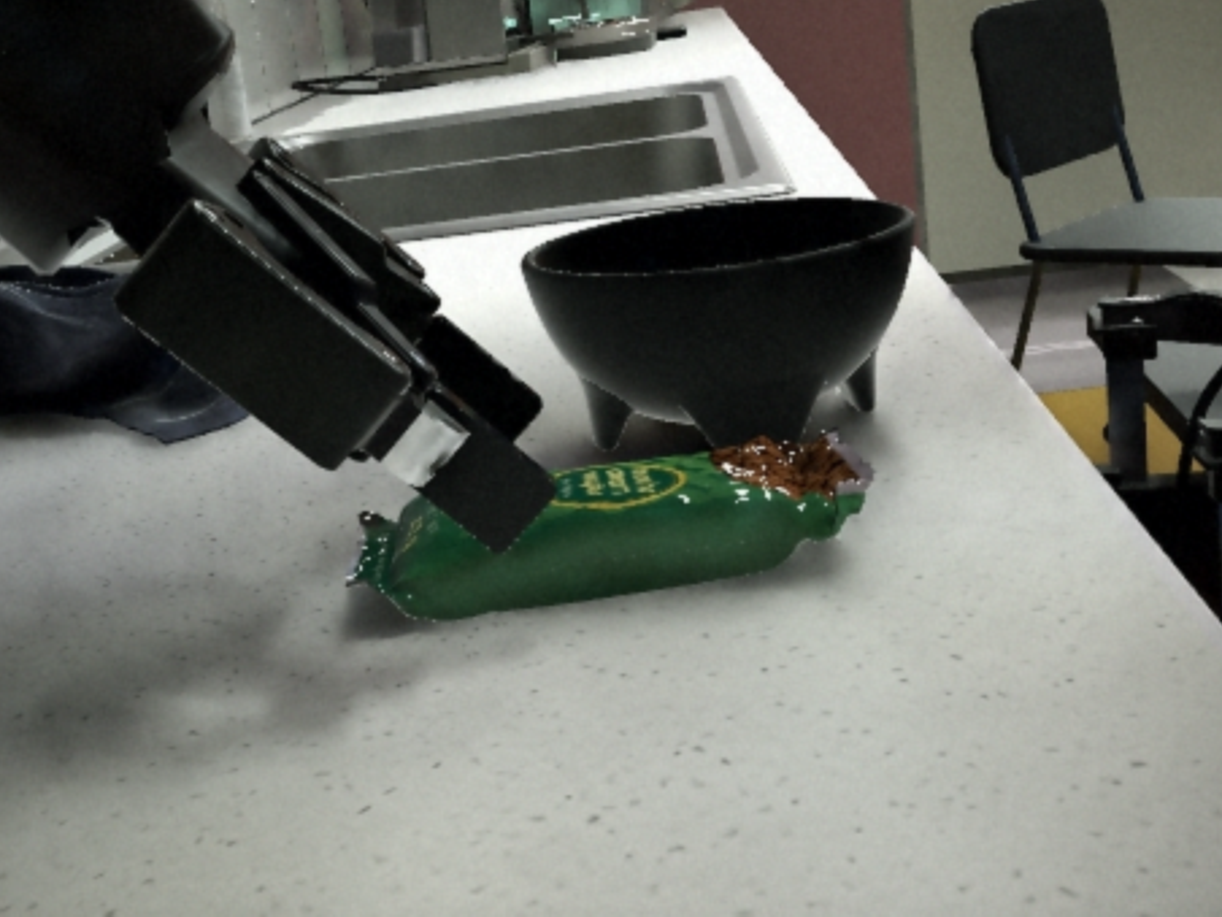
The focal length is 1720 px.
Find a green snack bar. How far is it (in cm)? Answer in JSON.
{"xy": [652, 515], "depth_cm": 41.4}
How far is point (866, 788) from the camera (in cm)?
31.2
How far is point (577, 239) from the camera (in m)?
0.57
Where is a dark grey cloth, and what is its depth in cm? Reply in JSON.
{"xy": [1, 325], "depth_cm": 68.7}
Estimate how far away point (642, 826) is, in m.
0.31
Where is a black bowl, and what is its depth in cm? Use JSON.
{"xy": [661, 342], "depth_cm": 49.2}
